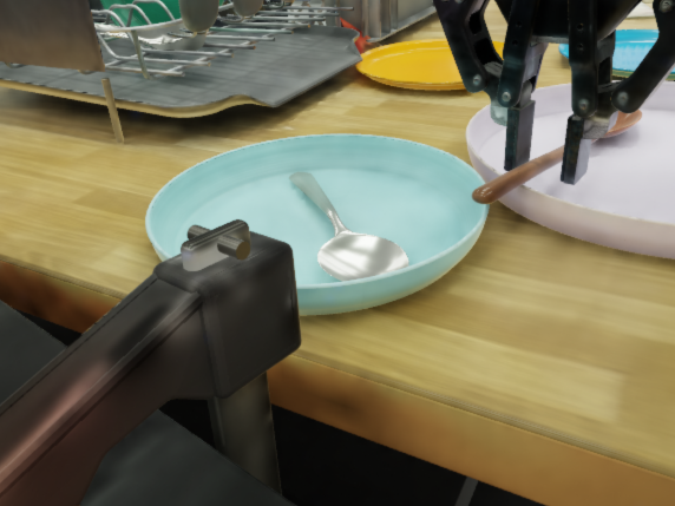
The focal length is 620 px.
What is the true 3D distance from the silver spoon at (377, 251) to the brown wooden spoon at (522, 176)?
3.4 inches
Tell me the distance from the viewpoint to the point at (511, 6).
12.2 inches
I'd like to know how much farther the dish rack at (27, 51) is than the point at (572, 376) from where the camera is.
10.1 inches
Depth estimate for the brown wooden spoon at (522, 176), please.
12.7 inches
